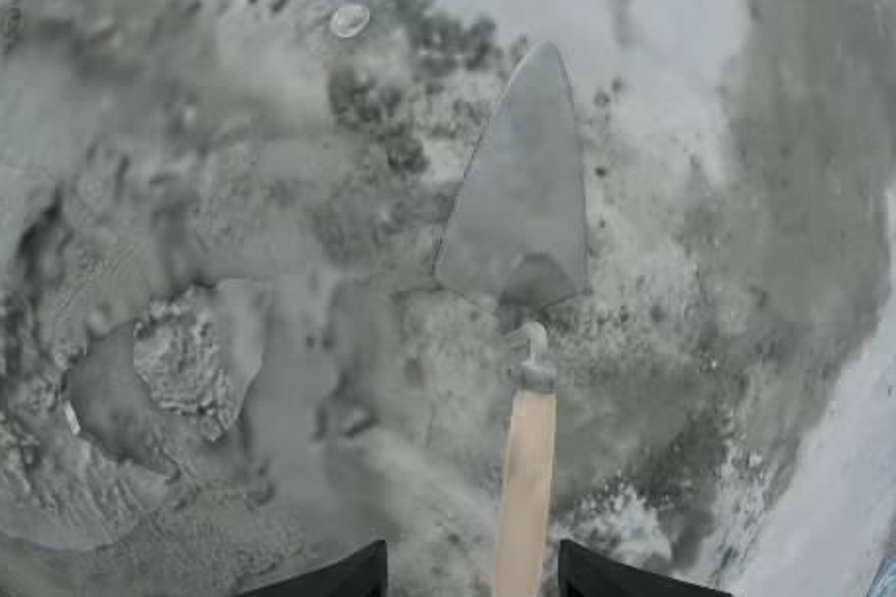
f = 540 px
Query: Find the gripper-frame vertical offset from the pointing axis to the hand trowel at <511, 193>. Use mm.
Result: Roughly 122 mm up.
Query: Side offset from my fingertips to the surface at <8, 507> in mm?
Result: Just about 349 mm to the left.
Query: Is it a move to the right to line the TCP up with the hand trowel? Yes or no?
Result: yes
Query: I need to know whether the surface at <67, 541> is less than 710 mm from the hand's fingertips. Yes or no?
Result: yes
Query: Camera frame question: should the TCP go up or down to point at the surface at <8, 507>?
Result: Down, toward the surface at <8, 507>.
Query: Is the target, the surface at <490, 146>, left or right of where the fingers are?
Result: Right, judging by the image.
Query: What's the vertical misalignment between the gripper heading and the surface at <490, 146>, seen in the wrist cam in mm?
Result: Roughly 153 mm up.
Query: distance camera the hand trowel
Use mm.
Result: I'd estimate 351 mm.
